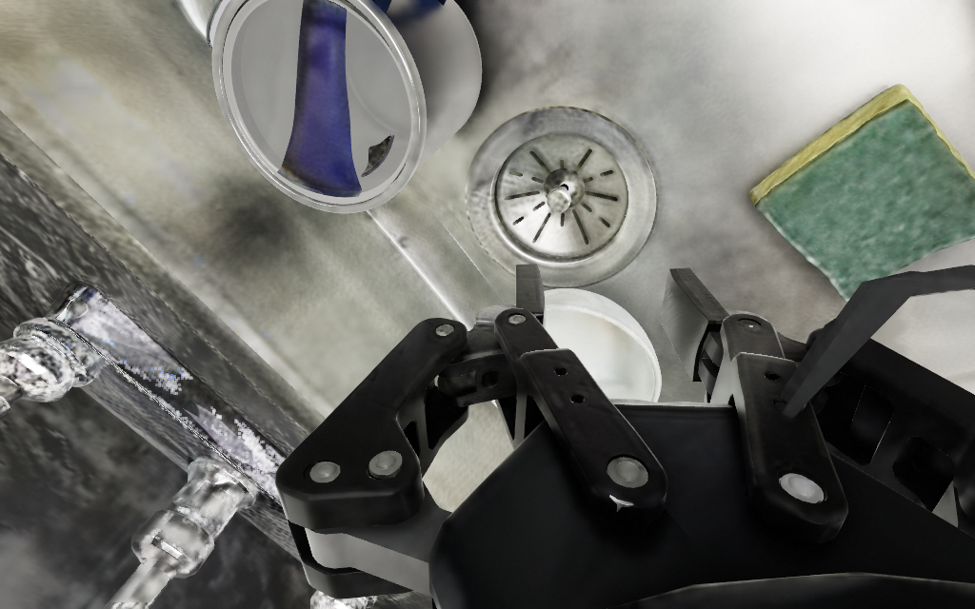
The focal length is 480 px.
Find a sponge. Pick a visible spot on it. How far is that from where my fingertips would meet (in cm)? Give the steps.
Where the fingertips would meet: pixel (598, 288), depth: about 17.0 cm
Sponge: pixel (878, 158), depth: about 22.9 cm
Ahead = object depth - fingertip depth = 22.9 - 17.0 = 5.9 cm
Right of the fingertips: about 14.8 cm
Down from the fingertips: about -6.4 cm
Distance = sqrt(ahead^2 + right^2 + down^2) = sqrt(5.9^2 + 14.8^2 + (-6.4)^2) = 17.2 cm
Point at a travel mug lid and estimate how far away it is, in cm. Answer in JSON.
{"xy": [278, 89], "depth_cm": 19.6}
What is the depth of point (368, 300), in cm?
31.0
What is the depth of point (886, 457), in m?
0.103
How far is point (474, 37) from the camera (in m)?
0.252
